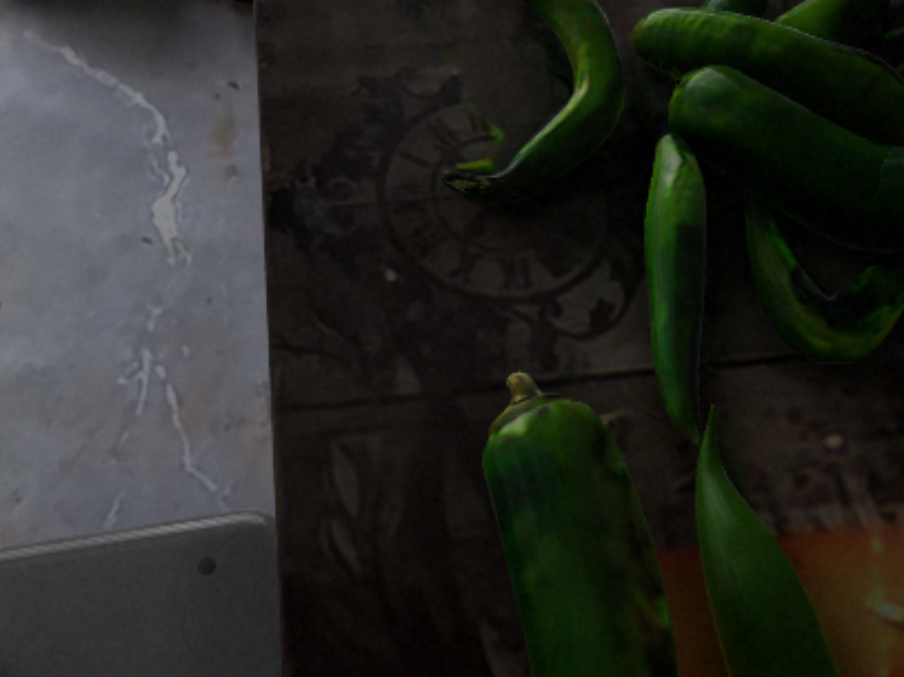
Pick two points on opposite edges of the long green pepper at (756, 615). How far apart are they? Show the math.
Real span ≈ 2.1 cm
Opposite edges: (717, 630), (808, 596)
Span in pixels = √((808 - 717)² + (630 - 596)²) = 97 px
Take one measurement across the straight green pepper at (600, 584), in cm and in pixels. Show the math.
Real span ≈ 2.9 cm
Opposite edges: (515, 601), (661, 573)
Span in pixels = √((661 - 515)² + (601 - 573)²) = 149 px
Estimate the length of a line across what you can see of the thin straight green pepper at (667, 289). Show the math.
Real span ≈ 1.5 cm
Opposite edges: (648, 289), (704, 289)
Span in pixels = 704 - 648 = 56 px
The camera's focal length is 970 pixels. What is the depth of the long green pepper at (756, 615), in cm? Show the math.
Distance from the camera = focal length × real span / span in pixels = 970 × 2.1 / 97 = 21.0 cm
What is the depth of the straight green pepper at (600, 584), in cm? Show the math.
Distance from the camera = focal length × real span / span in pixels = 970 × 2.9 / 149 = 18.9 cm
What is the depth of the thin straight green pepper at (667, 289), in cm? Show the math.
Distance from the camera = focal length × real span / span in pixels = 970 × 1.5 / 56 = 26.0 cm
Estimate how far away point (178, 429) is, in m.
1.022
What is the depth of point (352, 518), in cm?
23.9
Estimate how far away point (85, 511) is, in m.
0.971
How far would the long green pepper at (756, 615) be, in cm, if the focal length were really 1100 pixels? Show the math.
Distance from the camera = focal length × real span / span in pixels = 1100 × 2.1 / 97 = 23.8 cm
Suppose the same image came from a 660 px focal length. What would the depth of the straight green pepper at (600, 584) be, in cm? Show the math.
Distance from the camera = focal length × real span / span in pixels = 660 × 2.9 / 149 = 12.8 cm
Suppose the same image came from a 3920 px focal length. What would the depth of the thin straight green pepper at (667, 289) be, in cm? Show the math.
Distance from the camera = focal length × real span / span in pixels = 3920 × 1.5 / 56 = 105.0 cm
